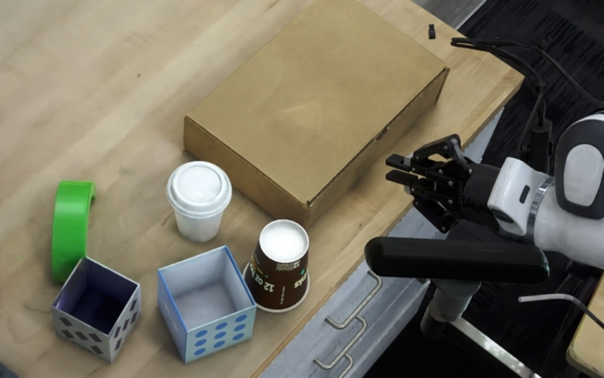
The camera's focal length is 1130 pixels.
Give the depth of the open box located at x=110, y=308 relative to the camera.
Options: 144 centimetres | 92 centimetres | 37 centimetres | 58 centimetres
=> 144 centimetres
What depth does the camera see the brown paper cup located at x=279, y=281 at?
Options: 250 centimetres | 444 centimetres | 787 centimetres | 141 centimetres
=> 141 centimetres
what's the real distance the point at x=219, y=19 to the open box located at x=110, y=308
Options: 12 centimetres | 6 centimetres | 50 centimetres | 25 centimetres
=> 50 centimetres
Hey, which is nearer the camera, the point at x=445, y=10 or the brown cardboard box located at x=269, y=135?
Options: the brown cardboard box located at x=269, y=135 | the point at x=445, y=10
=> the brown cardboard box located at x=269, y=135
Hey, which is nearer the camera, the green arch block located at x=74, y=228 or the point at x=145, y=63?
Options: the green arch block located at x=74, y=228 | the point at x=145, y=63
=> the green arch block located at x=74, y=228
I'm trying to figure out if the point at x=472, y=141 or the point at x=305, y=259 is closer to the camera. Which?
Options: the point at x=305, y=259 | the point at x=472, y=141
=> the point at x=305, y=259
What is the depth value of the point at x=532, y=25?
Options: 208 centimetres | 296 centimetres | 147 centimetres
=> 296 centimetres
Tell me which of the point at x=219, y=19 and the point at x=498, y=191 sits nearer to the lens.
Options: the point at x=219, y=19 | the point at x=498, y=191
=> the point at x=498, y=191
